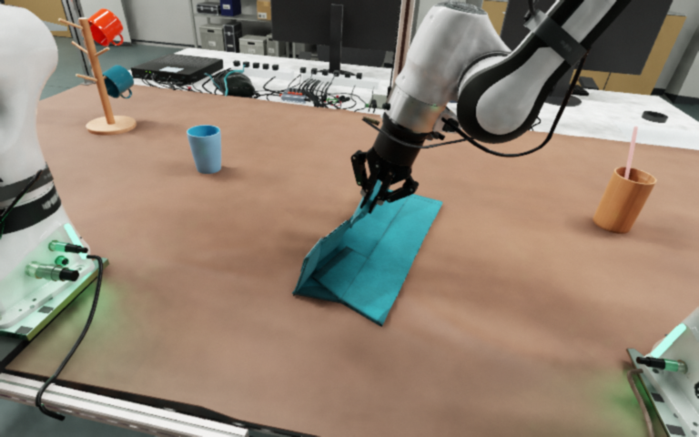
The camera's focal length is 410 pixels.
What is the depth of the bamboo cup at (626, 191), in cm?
89.1
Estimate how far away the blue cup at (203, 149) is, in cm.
103.8
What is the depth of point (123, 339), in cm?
60.2
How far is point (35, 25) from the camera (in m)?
0.564
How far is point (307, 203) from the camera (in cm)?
94.9
